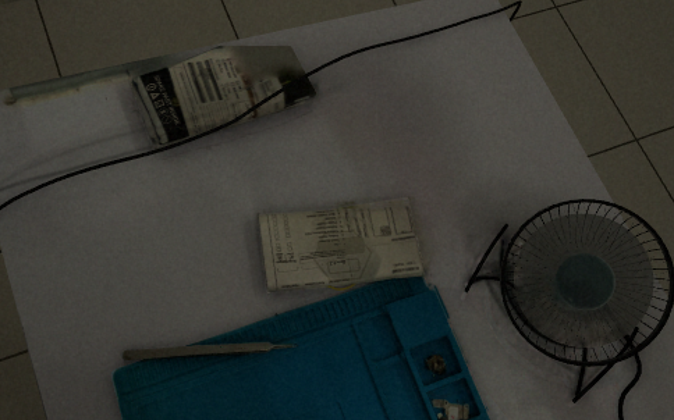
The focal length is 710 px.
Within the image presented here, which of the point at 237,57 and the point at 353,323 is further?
the point at 237,57

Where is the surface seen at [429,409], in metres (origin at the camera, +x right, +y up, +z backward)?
(0.083, -0.180, -0.650)

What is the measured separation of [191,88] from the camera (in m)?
0.712

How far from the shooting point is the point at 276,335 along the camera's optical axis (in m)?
0.662

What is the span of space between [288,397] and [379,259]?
6.08 inches

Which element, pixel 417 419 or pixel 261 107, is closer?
pixel 417 419

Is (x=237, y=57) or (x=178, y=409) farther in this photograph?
(x=237, y=57)

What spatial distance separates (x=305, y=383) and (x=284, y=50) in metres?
0.340

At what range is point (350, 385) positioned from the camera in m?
0.656

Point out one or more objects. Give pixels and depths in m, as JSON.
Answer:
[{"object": "desk fan", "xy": [585, 294], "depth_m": 0.651}, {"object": "metal tweezers", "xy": [138, 353], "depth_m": 0.629}]

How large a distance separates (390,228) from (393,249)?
0.021m

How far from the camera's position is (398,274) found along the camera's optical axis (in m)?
0.694

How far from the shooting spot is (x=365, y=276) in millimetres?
686

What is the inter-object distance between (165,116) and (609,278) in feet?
1.459

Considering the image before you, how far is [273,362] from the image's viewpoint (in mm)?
653

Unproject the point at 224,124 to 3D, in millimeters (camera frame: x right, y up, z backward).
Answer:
(-108, 82, -684)

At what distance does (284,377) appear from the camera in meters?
0.649

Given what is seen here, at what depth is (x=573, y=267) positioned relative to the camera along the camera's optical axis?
653 millimetres
